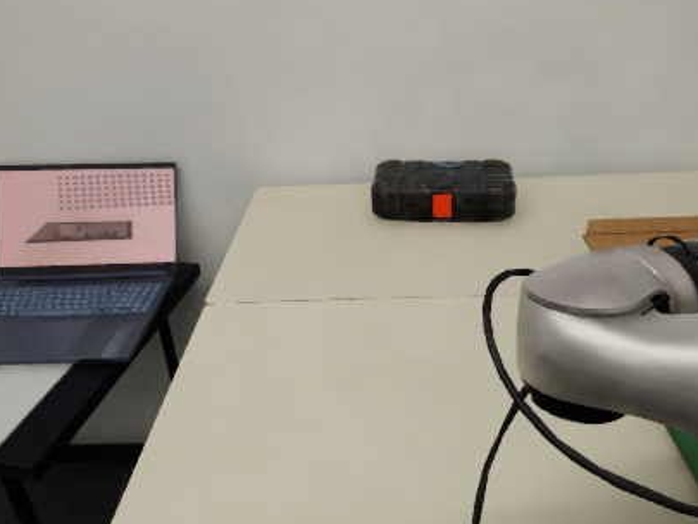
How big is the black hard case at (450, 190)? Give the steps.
Actual size ≈ 24.9 cm
Edges: (370, 190), (517, 190)
Size in pixels = 517 − 370 = 147 px
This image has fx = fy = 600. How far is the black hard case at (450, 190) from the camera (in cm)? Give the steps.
Depth = focal length × actual size / size in pixels = 600 × 24.9 / 147 = 101.6 cm
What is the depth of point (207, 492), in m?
0.576
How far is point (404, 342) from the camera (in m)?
0.760
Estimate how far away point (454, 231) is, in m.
1.013
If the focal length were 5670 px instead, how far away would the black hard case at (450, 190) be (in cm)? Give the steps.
Depth = focal length × actual size / size in pixels = 5670 × 24.9 / 147 = 960.4 cm
